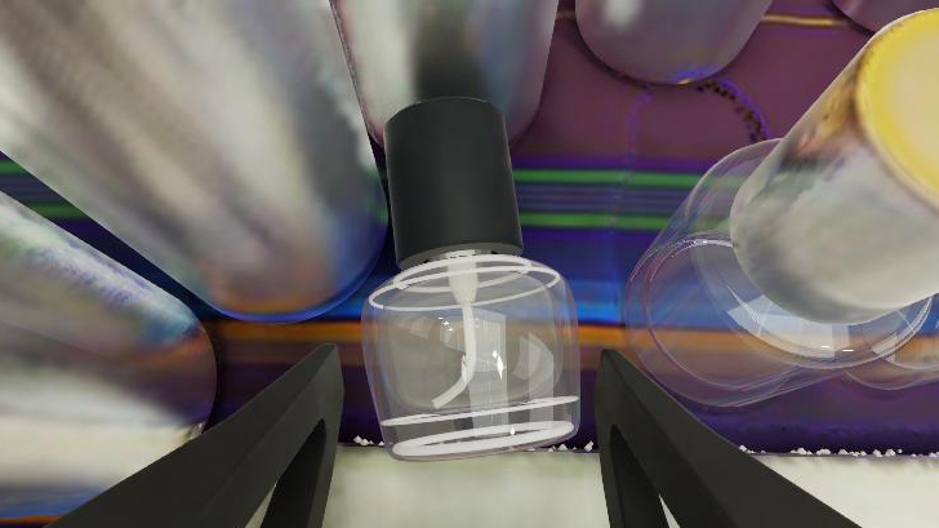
nearest to the jaws — the black cylinder located at x=446, y=196 or the spot at x=666, y=5?
The black cylinder located at x=446, y=196
Find the left/right offset of the spot at x=324, y=300 relative to the tips of the gripper. Use centimeters. A rough figure will do.
3cm to the left
Determine if the end effector, advanced 2cm along its pointing direction, would still be short of the spot at x=559, y=229. (yes/no)
Yes
